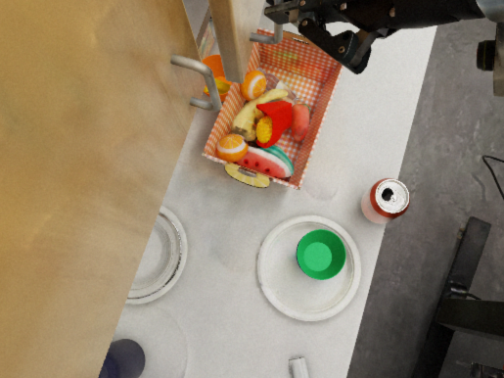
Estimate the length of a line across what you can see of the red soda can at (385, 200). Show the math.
Actual size ≈ 6.4 cm
Edges: (371, 187), (400, 215)
Size in the image = √((400 - 371)² + (215 - 187)²) = 40 px
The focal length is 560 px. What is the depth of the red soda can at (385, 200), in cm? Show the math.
Depth = focal length × actual size / size in the image = 560 × 6.4 / 40 = 89.6 cm
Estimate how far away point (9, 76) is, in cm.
22.2
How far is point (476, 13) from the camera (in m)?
0.358
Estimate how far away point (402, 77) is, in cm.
109.4
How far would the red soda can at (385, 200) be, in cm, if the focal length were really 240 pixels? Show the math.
Depth = focal length × actual size / size in the image = 240 × 6.4 / 40 = 38.4 cm
